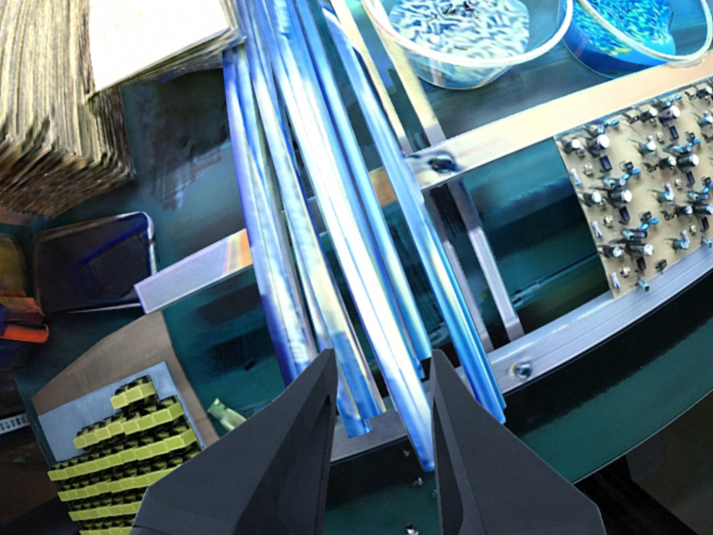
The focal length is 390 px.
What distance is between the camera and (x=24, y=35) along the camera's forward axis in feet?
0.56

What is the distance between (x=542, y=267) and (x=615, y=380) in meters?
0.12

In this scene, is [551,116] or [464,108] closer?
[551,116]

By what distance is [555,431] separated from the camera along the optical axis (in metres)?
0.26

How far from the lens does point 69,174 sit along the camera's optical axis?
240 millimetres

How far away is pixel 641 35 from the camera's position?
0.749 feet

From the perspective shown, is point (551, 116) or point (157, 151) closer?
point (551, 116)

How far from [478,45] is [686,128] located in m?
0.17

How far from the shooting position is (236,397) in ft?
0.98

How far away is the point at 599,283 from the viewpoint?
264 millimetres

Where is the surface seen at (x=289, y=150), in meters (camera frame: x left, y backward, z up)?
(0.040, -0.221, 0.068)

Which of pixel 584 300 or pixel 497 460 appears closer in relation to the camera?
pixel 497 460

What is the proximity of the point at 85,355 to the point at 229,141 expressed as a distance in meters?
0.25

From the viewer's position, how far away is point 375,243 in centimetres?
19.6

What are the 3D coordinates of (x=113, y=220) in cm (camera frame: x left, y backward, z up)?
(21.9, -30.7, 3.7)

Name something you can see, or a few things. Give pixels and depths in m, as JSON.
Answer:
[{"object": "beige circuit board panel", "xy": [685, 193], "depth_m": 0.198}, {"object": "metal rail", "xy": [557, 337], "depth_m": 0.214}]

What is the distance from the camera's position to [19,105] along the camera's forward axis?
0.17 metres

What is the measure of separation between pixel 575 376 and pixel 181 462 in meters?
0.33
